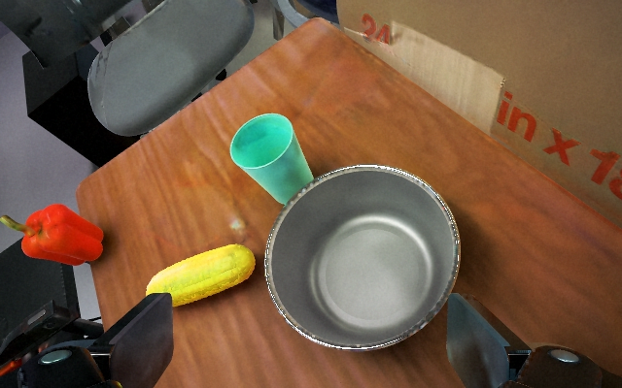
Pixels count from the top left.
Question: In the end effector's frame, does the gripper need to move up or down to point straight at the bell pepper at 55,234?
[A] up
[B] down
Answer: [B] down

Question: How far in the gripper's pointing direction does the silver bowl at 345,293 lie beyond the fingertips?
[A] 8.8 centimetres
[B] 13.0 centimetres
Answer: [B] 13.0 centimetres

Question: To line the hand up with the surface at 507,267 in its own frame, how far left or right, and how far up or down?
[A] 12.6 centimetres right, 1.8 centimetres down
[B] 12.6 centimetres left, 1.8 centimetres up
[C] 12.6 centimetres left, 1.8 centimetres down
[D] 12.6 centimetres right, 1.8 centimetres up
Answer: [A] 12.6 centimetres right, 1.8 centimetres down

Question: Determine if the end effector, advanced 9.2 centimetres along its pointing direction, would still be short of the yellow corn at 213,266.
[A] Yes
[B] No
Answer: [A] Yes

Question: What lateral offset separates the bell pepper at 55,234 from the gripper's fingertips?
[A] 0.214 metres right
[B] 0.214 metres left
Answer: [B] 0.214 metres left

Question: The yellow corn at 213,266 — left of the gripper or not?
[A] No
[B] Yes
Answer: [B] Yes

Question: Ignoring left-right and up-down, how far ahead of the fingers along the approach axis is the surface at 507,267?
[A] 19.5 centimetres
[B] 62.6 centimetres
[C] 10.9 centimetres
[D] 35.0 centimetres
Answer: [C] 10.9 centimetres

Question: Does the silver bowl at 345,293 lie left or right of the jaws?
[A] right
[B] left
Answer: [A] right

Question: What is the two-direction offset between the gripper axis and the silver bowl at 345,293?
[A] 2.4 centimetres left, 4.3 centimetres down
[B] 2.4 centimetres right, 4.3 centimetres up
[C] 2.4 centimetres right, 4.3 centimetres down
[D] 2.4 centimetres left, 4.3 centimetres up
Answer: [C] 2.4 centimetres right, 4.3 centimetres down

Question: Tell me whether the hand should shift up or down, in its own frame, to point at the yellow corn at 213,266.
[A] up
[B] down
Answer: [B] down

